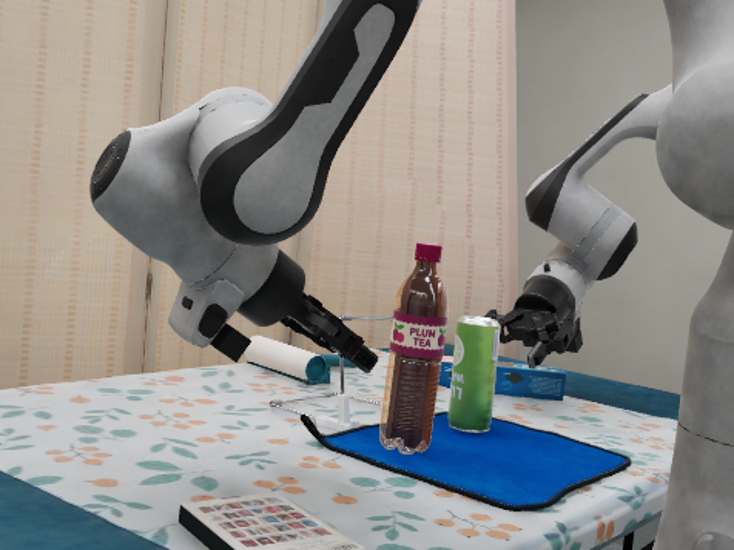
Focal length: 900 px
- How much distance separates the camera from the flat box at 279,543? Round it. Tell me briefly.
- Around 0.7m.
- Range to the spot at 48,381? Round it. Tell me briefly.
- I'd estimate 1.5m.
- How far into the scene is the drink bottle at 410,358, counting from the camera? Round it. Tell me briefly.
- I'd say 1.0m.
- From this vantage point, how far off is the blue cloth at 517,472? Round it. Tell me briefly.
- Roughly 1.0m from the viewpoint.
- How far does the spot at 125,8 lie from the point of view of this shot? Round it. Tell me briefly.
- Its depth is about 1.4m.
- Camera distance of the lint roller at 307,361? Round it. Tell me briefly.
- 1.4m from the camera.
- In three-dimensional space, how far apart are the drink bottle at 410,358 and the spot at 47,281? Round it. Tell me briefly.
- 0.7m or so.
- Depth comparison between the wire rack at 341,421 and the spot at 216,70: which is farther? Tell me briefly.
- It would be the spot at 216,70.
